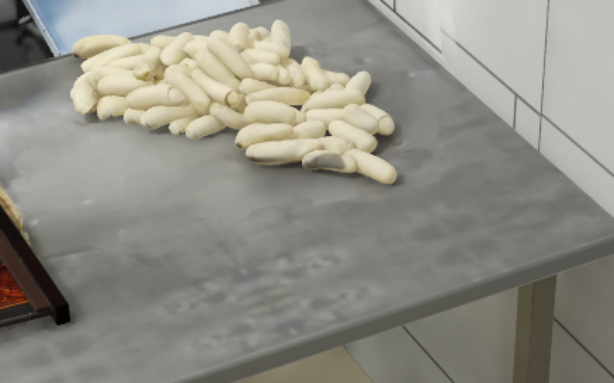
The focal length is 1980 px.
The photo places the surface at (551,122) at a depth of 2.77 metres.
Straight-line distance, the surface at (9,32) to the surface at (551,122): 0.96 metres.
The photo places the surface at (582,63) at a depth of 2.65 metres.
